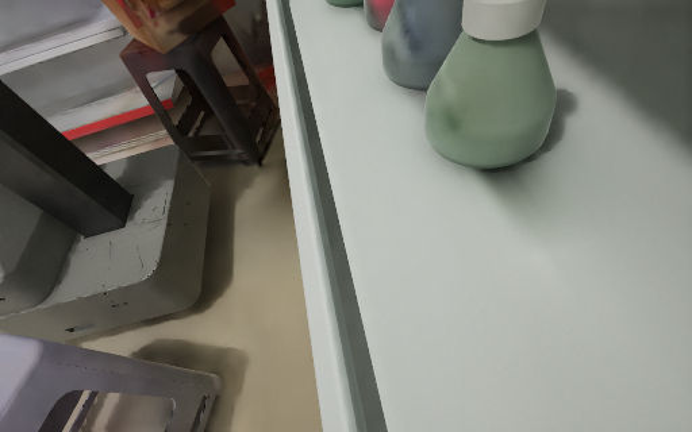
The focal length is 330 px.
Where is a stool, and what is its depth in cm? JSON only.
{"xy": [238, 135], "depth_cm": 125.1}
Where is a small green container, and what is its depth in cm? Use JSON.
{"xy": [510, 114], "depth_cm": 12.3}
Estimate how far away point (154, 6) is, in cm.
91.7
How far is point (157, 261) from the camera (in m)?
0.805
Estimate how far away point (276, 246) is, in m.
1.074
